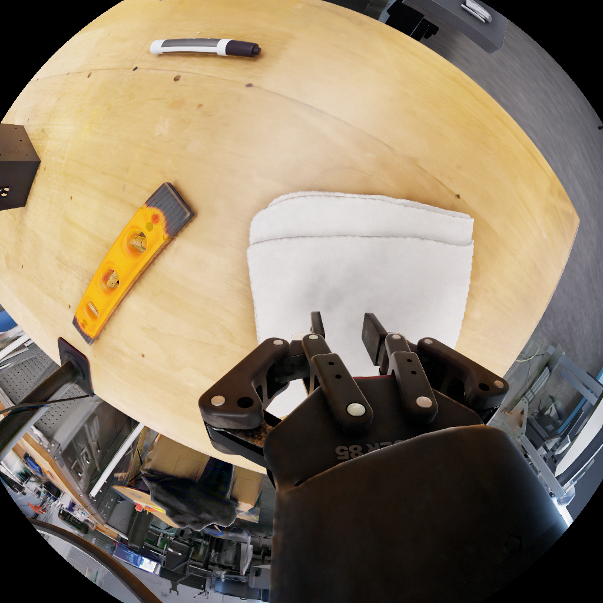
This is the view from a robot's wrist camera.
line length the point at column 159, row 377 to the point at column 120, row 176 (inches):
9.1
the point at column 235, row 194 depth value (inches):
7.1
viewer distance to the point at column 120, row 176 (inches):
6.7
